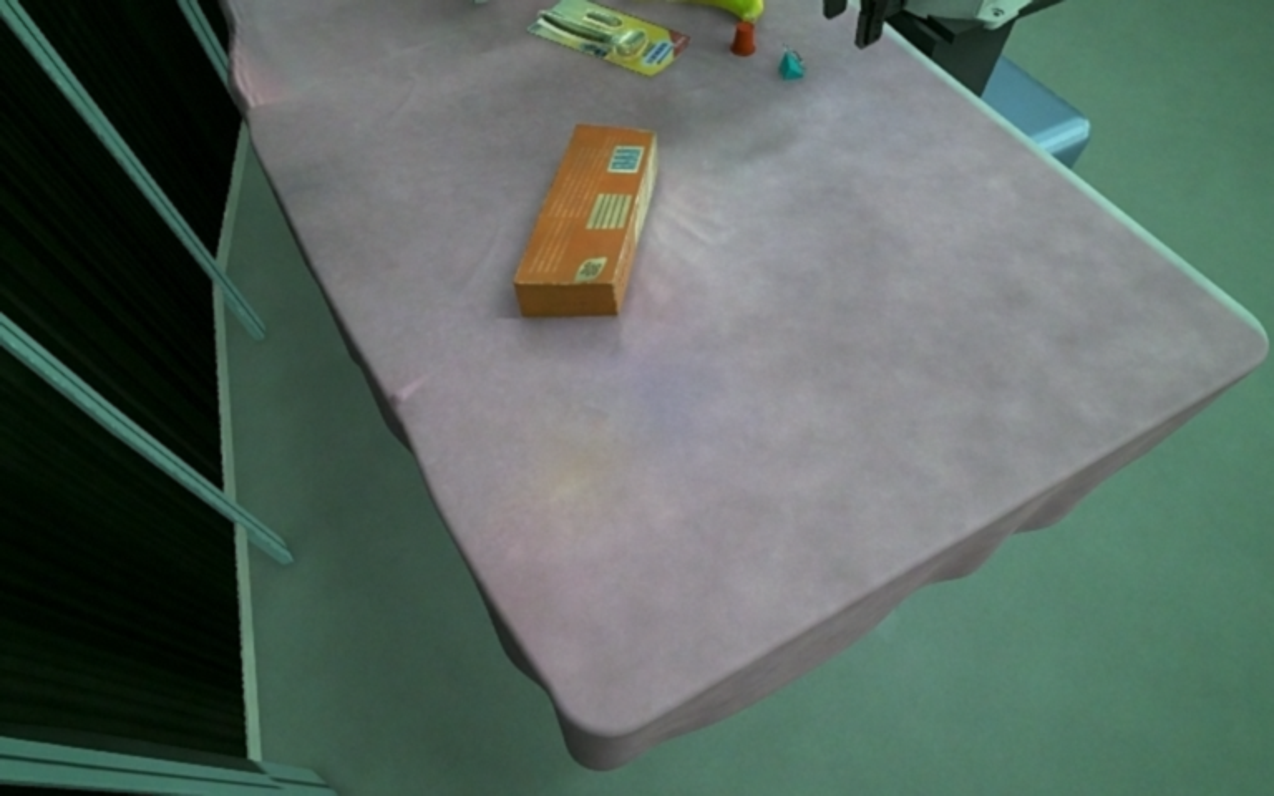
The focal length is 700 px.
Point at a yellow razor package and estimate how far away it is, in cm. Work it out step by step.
Pixel: (651, 50)
Endpoints: (540, 10), (676, 59)
Size in the image = sqrt((676 - 540)^2 + (59 - 10)^2) = 145 px
True size: about 18.8 cm
Distance from the camera = focal length * true size / size in the image = 700 * 18.8 / 145 = 90.8 cm
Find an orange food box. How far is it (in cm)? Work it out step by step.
Pixel: (593, 259)
Endpoints: (541, 210), (639, 237)
Size in the image = sqrt((639 - 541)^2 + (237 - 210)^2) = 102 px
True size: about 9.7 cm
Distance from the camera = focal length * true size / size in the image = 700 * 9.7 / 102 = 66.6 cm
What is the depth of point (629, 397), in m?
0.601
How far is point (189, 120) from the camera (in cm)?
140.0
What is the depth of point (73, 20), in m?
1.087
